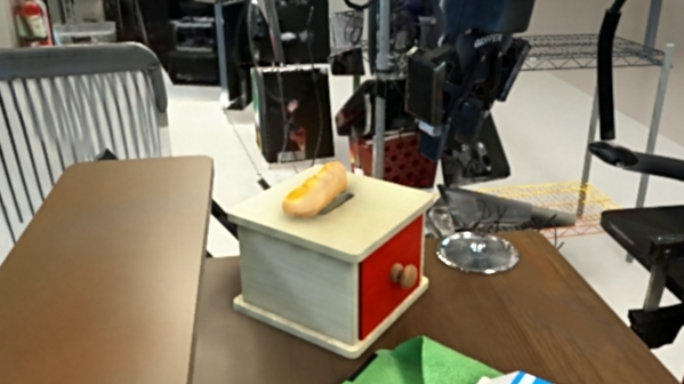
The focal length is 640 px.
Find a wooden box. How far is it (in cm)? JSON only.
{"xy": [330, 304], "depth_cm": 58.0}
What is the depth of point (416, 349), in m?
0.567
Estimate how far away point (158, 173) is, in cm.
64.7
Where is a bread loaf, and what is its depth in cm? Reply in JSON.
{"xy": [294, 204], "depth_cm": 58.8}
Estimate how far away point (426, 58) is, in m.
0.491
